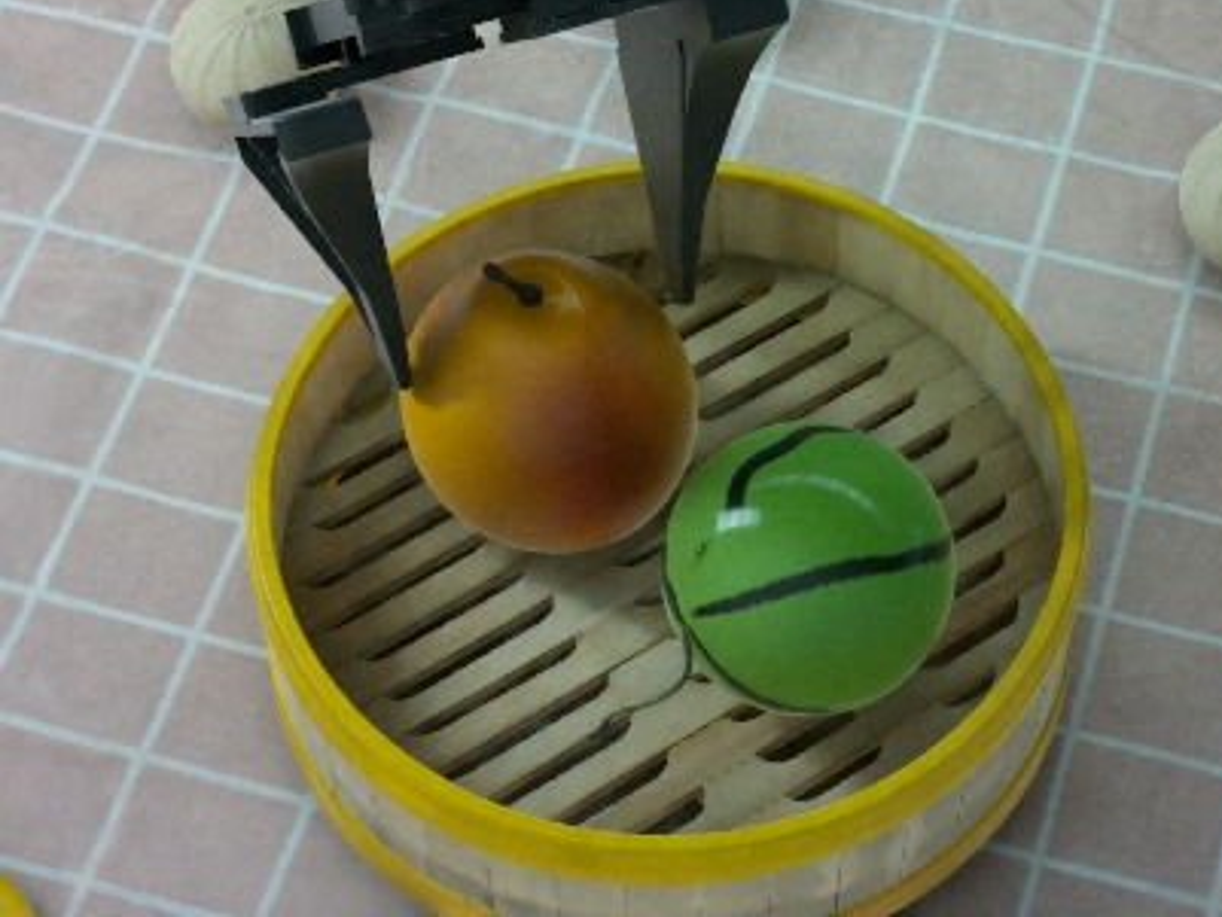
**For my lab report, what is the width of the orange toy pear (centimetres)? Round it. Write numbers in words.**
eight centimetres

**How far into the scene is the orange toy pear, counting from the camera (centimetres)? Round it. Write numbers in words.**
eighty-three centimetres

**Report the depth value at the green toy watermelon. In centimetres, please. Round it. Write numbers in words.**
eighty-one centimetres

